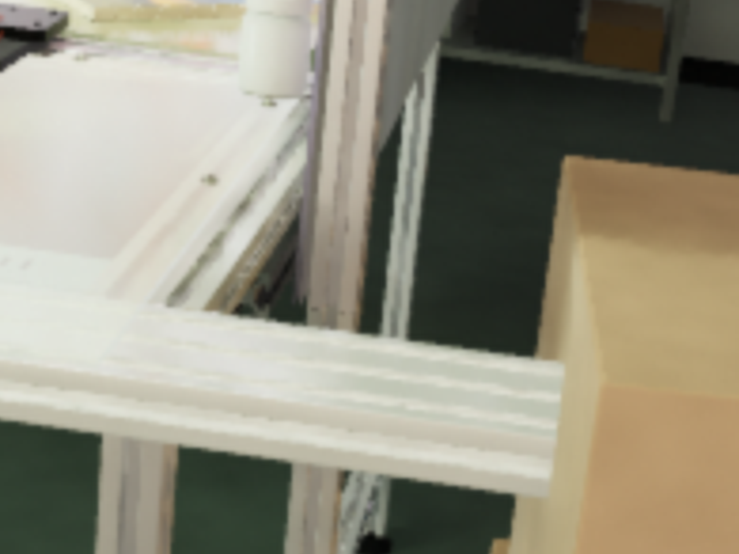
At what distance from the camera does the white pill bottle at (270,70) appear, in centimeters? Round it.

124 cm

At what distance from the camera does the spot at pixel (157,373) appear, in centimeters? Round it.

82 cm

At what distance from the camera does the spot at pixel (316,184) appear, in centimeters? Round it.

113 cm

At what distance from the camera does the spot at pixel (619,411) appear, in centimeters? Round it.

89 cm

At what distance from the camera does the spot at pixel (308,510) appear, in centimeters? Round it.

119 cm

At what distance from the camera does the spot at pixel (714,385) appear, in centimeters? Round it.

89 cm

